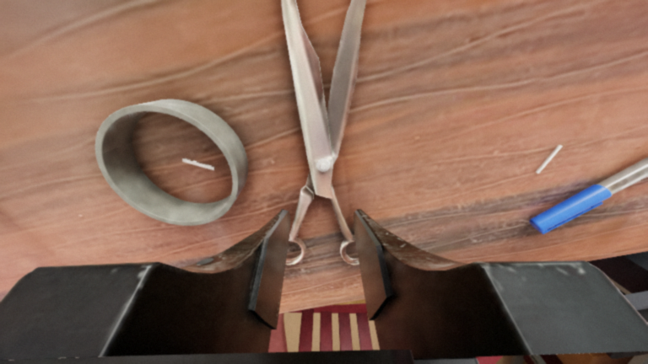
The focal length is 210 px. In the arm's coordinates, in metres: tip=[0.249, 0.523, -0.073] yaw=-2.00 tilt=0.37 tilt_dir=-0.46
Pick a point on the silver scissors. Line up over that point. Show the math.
Silver scissors: pixel (310, 109)
Spot straight below the gripper: (320, 203)
Error right in the image ≈ -0.004 m
Error up in the image ≈ 0.064 m
Image right, in the arm's axes = (cos(yaw), sin(yaw)) = (cos(-2.00), sin(-2.00)) = (-0.416, -0.909)
Image up, in the arm's axes = (-sin(yaw), cos(yaw)) = (0.909, -0.416)
Move = error right × image right + error up × image up = -0.004 × (-0.416, -0.909) + 0.064 × (0.909, -0.416) = (0.060, -0.023) m
Target = tip + move = (0.249, 0.523) + (0.060, -0.023) = (0.309, 0.500) m
Distance to move = √(0.060² + (-0.023)²) = 0.064 m
Lined up before moving (within 0.02 m)? 0.064 ≥ 0.02, so no
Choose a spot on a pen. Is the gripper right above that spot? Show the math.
Pen: pixel (642, 171)
Spot straight below the gripper: (320, 203)
Error right in the image ≈ 0.204 m
Error up in the image ≈ 0.026 m
Image right, in the arm's axes = (cos(yaw), sin(yaw)) = (cos(-2.00), sin(-2.00)) = (-0.416, -0.909)
Image up, in the arm's axes = (-sin(yaw), cos(yaw)) = (0.909, -0.416)
Move = error right × image right + error up × image up = 0.204 × (-0.416, -0.909) + 0.026 × (0.909, -0.416) = (-0.061, -0.196) m
Target = tip + move = (0.249, 0.523) + (-0.061, -0.196) = (0.188, 0.327) m
Distance to move = √((-0.061)² + (-0.196)²) = 0.205 m
Lined up (within 0.02 m)? 0.205 ≥ 0.02, so no
